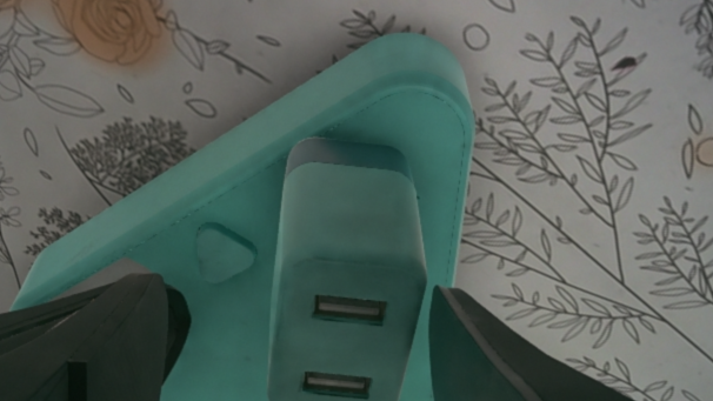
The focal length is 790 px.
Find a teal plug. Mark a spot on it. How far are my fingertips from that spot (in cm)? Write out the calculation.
Where the fingertips would meet: pixel (295, 274), depth ≈ 14.3 cm
Teal plug: pixel (370, 244), depth ≈ 13.7 cm
Ahead = object depth - fingertip depth = 13.7 - 14.3 = -0.6 cm
Right of the fingertips ≈ 1.3 cm
Down from the fingertips ≈ -0.6 cm
Total distance = √(ahead² + right² + down²) = √((-0.6)² + 1.3² + (-0.6)²) = 1.6 cm
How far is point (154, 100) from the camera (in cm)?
21.9
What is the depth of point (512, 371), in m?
0.10
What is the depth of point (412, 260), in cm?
13.5
